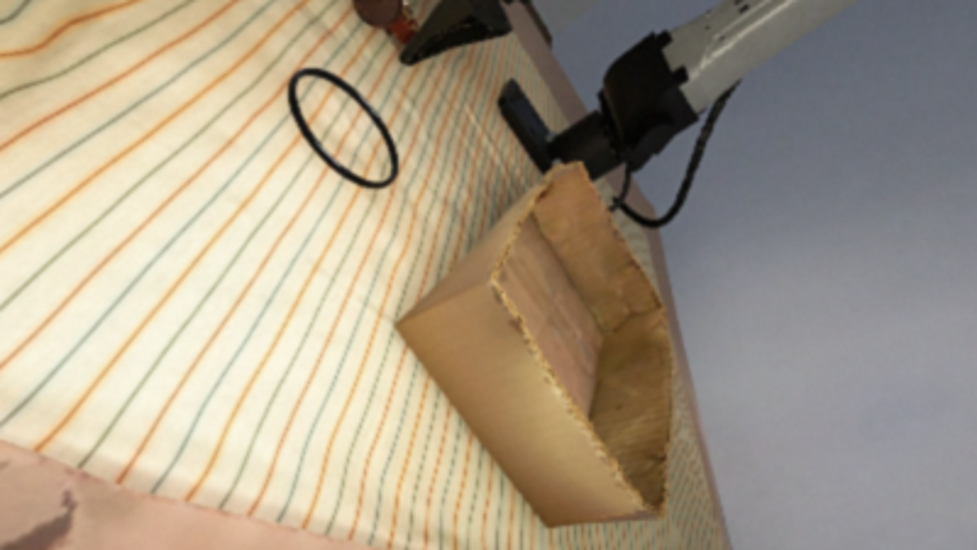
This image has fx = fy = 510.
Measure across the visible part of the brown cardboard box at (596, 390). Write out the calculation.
Real size ≈ 17.7 cm
Endpoints: (481, 237), (669, 487)
Apparent size = √((669 − 481)² + (487 − 237)²) = 313 px
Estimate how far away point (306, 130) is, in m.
0.246
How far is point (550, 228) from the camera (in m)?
0.451
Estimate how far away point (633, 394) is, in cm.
38.5
